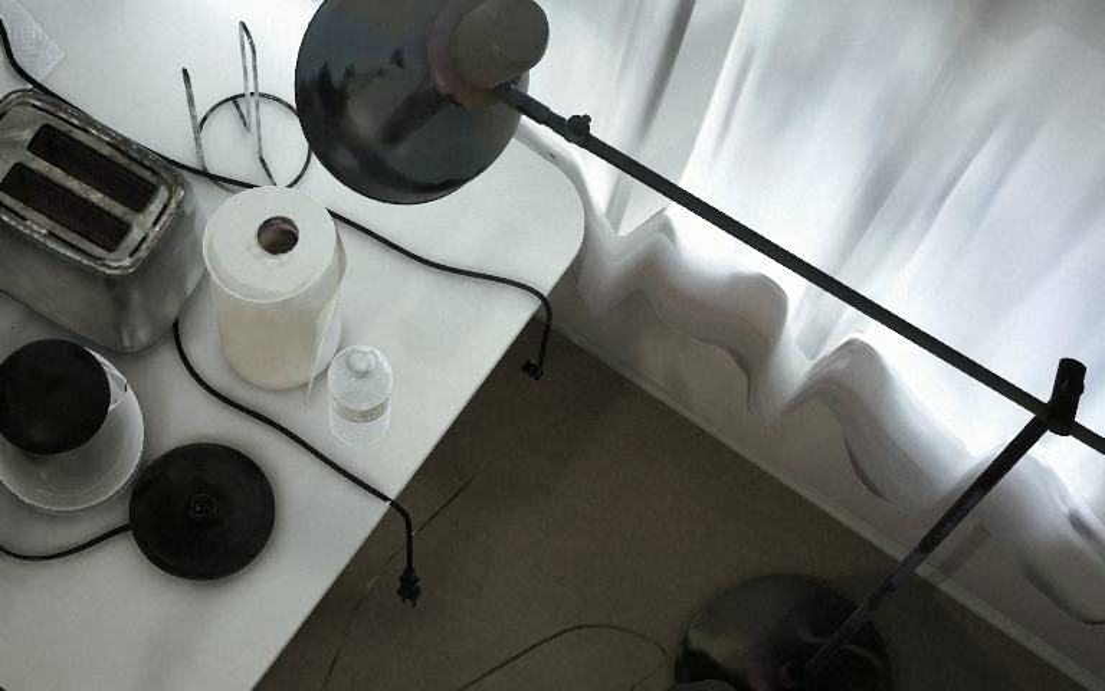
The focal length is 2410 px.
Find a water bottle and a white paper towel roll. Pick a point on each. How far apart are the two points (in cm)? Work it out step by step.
Water bottle: at (361, 423), depth: about 241.9 cm
White paper towel roll: at (292, 339), depth: about 238.8 cm
Difference in the image plane: about 10.8 cm
Depth difference = 241.9 - 238.8 = 3.1 cm
Straight-line distance = sqrt(difference in the image plane^2 + depth difference^2) = sqrt(10.8^2 + 3.1^2) = 11.2 cm
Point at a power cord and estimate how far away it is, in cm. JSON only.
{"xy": [39, 557], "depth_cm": 242.0}
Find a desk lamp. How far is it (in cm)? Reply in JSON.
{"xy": [416, 118], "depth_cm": 199.5}
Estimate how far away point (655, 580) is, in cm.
325.3
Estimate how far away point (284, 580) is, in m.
2.45
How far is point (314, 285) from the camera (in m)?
2.27
